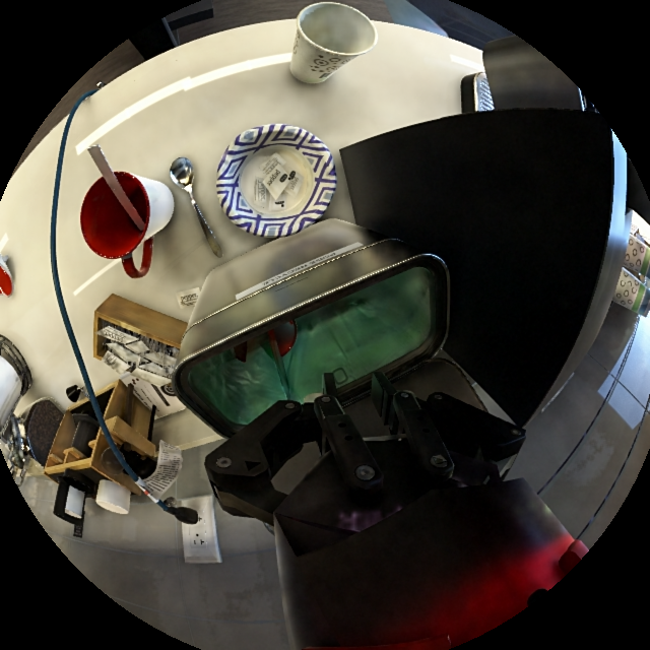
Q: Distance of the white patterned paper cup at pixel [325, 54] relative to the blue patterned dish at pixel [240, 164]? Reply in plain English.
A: About 17.3 centimeters, straight-line.
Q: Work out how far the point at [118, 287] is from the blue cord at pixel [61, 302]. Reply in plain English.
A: Roughly 13.5 centimeters in a straight line.
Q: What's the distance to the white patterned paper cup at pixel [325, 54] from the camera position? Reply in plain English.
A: Around 12.9 centimeters.
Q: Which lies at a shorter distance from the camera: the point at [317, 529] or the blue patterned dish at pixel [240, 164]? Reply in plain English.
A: I'd say the point at [317, 529].
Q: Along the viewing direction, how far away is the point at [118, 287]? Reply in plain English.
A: Maybe 27.4 centimeters.
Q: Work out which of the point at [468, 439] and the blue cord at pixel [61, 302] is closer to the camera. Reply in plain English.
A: The point at [468, 439] sits closer.
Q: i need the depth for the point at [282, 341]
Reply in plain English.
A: The camera is 30.2 centimeters from the point at [282, 341].
